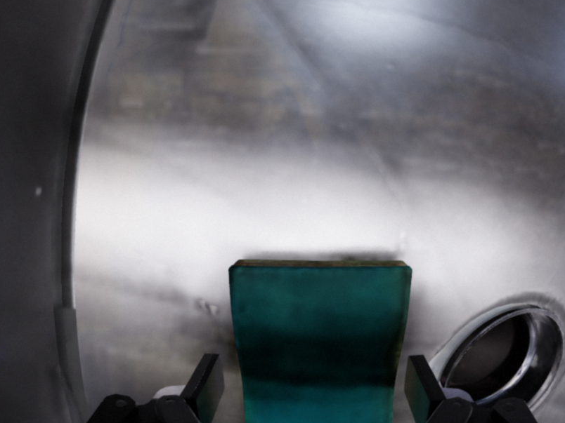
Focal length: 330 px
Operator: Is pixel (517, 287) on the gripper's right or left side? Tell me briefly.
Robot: Right, judging by the image.
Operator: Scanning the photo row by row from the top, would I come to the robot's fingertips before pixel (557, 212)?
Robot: No.
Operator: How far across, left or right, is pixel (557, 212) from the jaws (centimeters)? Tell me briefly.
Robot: Roughly 14.0 centimetres to the right.
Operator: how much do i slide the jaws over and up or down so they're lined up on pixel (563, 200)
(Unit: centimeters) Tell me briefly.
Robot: Approximately 14.4 centimetres to the right and 8.0 centimetres up.
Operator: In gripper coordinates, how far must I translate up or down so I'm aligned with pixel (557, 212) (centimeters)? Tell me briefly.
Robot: It's 7.4 centimetres up in the gripper's frame.
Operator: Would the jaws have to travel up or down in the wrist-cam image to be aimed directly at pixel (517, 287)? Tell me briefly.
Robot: Head up to aim at pixel (517, 287).
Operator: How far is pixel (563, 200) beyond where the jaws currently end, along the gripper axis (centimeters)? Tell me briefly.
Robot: About 0.5 centimetres, forward only.
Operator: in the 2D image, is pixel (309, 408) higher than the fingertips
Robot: No.
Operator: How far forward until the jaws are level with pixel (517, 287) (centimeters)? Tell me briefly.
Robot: Roughly 0.7 centimetres.
